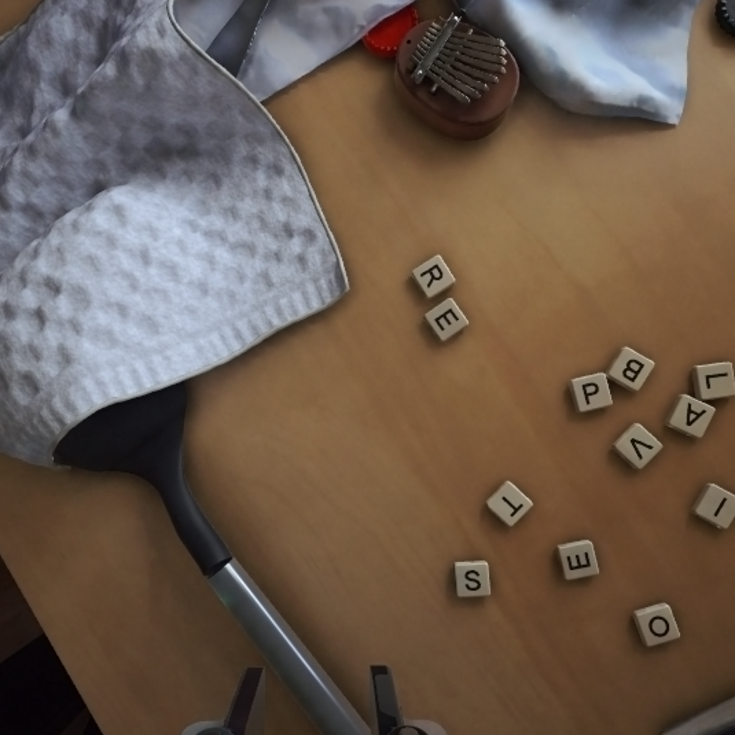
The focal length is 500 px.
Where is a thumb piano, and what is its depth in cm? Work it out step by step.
Location: (456, 55)
Edge pixels: (398, 46), (509, 108)
Size in the image = sqrt((509 - 398)^2 + (108 - 46)^2) = 127 px
True size: about 7.0 cm
Depth = focal length * true size / size in the image = 500 * 7.0 / 127 = 27.6 cm
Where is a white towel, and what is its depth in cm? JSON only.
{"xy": [76, 230], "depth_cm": 25.7}
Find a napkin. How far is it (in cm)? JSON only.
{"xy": [283, 51], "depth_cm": 29.2}
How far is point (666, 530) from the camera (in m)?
0.273
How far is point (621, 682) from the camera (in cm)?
27.4
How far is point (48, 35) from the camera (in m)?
0.284
